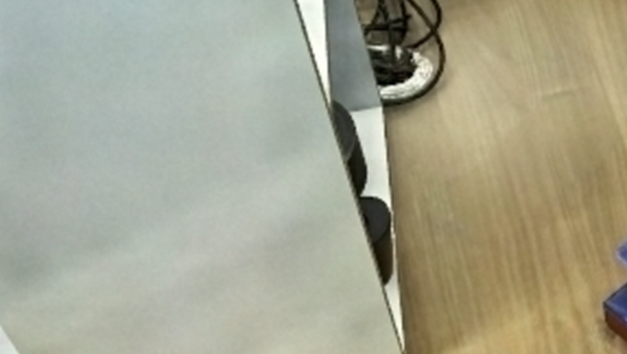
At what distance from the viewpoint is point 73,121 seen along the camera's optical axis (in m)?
0.92

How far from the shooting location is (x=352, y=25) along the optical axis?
49.65 inches

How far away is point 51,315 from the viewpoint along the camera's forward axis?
3.522 feet

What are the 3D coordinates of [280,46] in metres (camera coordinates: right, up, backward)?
(-0.021, 0.082, -0.873)

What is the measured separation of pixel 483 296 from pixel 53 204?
399 mm

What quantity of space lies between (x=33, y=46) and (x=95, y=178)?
125 millimetres

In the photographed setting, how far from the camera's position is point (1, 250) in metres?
1.01

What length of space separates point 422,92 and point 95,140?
0.50m

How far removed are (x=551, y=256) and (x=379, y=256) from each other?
0.16 m

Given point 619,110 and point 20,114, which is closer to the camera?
point 20,114

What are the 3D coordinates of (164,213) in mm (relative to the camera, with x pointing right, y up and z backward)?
(-105, -25, -989)

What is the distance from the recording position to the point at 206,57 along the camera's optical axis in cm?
87.8

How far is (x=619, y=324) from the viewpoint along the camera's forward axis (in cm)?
111.7

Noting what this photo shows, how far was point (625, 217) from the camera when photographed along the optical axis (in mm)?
1211

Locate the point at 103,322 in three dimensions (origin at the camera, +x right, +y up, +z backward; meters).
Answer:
(-0.161, -0.112, -1.082)

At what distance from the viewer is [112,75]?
887 mm

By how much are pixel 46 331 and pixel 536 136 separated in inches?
19.28

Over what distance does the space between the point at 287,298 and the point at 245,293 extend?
0.03 metres

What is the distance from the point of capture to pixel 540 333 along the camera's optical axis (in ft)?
3.78
